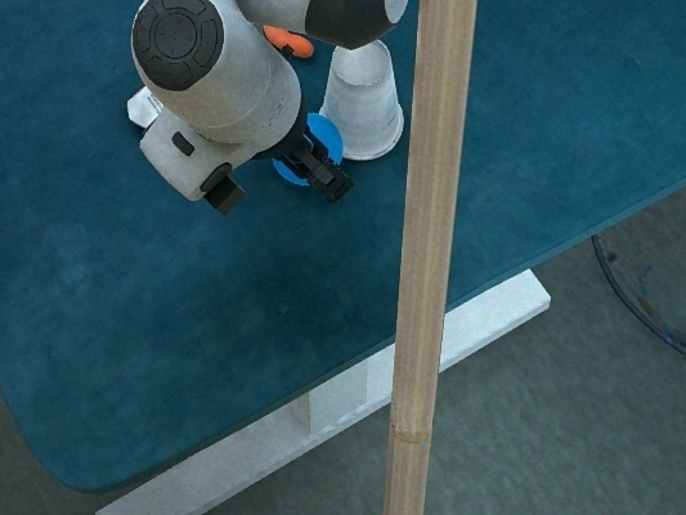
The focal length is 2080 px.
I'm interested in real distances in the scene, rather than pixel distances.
The distance of the point at (156, 220) from the point at (384, 1) is about 1.3 ft.
The distance between the camera and the point at (7, 370) comes out to 5.7 ft.
Measured point to point, the point at (483, 86) and the point at (225, 291) are 1.0 ft apart.
From the lens, the point at (384, 1) is about 4.9 ft away.
The camera sees the point at (483, 86) at a depth of 6.1 ft.
As far as I can tell, the point at (225, 291) is 5.8 ft from the camera.
The z-distance from the camera to the point at (156, 220) is 5.9 ft.
